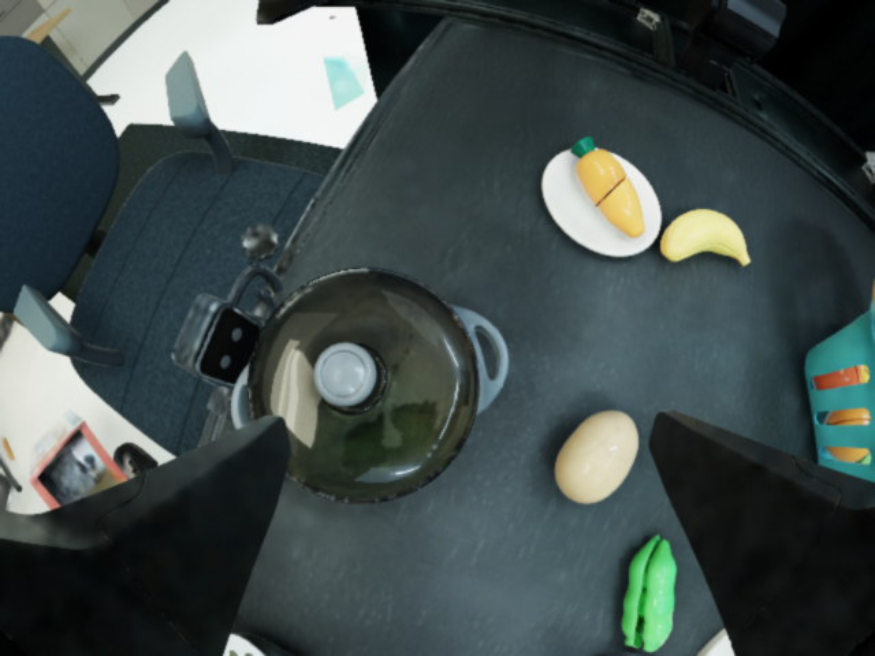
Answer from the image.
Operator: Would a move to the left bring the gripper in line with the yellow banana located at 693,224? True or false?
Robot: False.
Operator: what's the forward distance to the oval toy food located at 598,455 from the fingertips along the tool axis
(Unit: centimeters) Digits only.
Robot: 8.2
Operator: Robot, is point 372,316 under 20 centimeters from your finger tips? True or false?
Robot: True.
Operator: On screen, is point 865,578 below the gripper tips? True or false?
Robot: True.
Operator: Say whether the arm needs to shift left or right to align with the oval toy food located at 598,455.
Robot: right
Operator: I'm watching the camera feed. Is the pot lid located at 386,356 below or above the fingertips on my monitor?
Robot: Above.
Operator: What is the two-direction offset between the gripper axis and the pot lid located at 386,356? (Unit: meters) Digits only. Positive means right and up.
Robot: (-0.032, -0.014)
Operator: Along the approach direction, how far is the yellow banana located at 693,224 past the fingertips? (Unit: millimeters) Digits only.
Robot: 173
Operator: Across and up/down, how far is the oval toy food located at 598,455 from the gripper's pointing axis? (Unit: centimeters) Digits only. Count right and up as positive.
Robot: (7.6, -7.0)
